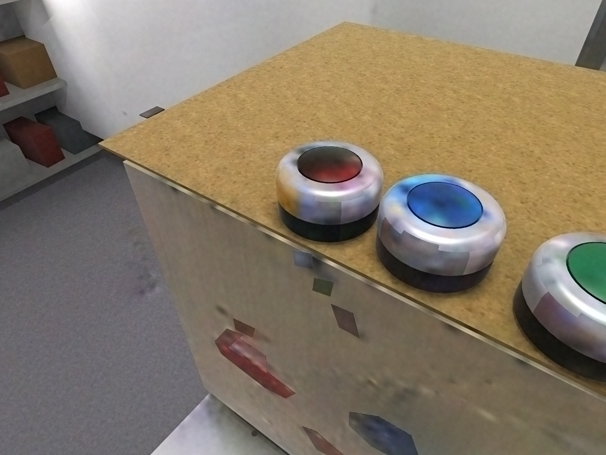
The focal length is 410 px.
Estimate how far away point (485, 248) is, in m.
0.217
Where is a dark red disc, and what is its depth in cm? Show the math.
Location: (320, 162)
Opposite edges: (297, 164), (361, 164)
Apparent size = 361 - 297 = 64 px
True size ≈ 4.1 cm
Distance = focal length · true size / apparent size = 410 · 4.1 / 64 = 26.3 cm
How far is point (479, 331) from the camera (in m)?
0.218
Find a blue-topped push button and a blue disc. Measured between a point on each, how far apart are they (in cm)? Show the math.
Blue-topped push button: at (457, 268), depth ≈ 22.0 cm
Blue disc: at (466, 211), depth ≈ 22.8 cm
Difference in the image plane ≈ 3.2 cm
Depth difference = 22.8 - 22.0 = 0.8 cm
Total distance = √(difference in the image plane² + depth difference²) = √(3.2² + 0.8²) = 3.3 cm
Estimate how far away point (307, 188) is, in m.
0.251
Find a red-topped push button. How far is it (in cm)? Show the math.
Location: (295, 195)
Opposite edges: (276, 191), (382, 191)
Apparent size = 382 - 276 = 106 px
True size ≈ 6.7 cm
Distance = focal length · true size / apparent size = 410 · 6.7 / 106 = 25.9 cm
